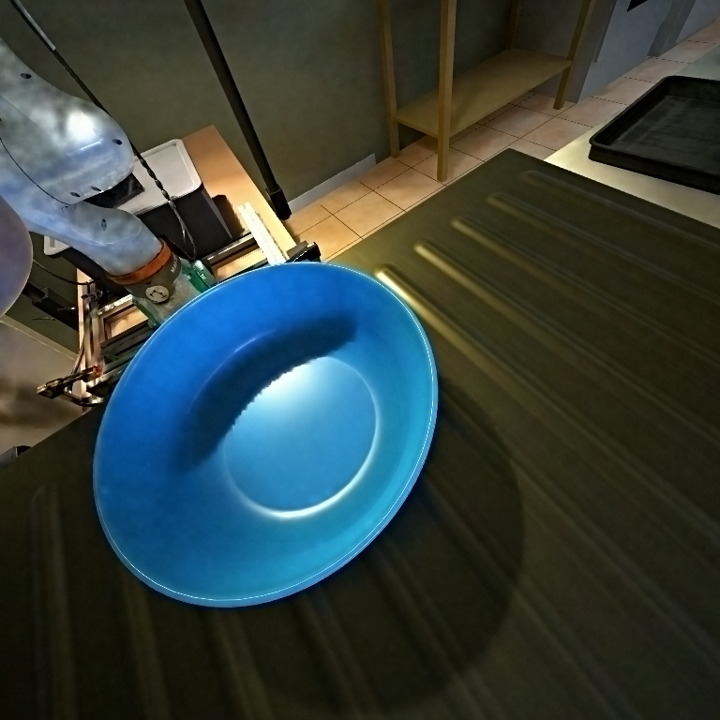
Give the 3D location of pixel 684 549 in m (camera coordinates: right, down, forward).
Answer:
(0.099, 0.058, 0.095)

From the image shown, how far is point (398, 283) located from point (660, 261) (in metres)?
0.12

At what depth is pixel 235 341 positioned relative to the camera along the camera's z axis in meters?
0.15

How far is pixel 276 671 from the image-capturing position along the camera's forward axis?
0.322 feet

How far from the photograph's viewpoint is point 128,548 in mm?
87

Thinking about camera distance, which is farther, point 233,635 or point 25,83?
point 25,83

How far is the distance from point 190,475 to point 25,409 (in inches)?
61.86

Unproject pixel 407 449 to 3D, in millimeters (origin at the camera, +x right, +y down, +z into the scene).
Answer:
(16, 30, 104)

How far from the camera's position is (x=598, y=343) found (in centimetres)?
13.3

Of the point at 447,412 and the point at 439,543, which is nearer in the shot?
the point at 439,543

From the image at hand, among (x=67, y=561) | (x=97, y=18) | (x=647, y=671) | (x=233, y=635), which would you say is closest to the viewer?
(x=647, y=671)

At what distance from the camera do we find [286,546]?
106mm

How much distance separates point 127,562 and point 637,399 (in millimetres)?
175

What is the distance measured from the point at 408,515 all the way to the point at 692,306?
5.88 inches

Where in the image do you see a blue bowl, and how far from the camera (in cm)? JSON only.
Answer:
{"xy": [319, 409], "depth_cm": 13.8}

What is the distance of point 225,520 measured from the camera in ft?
0.38

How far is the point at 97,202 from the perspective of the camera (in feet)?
2.29

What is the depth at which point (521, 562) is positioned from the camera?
0.330ft
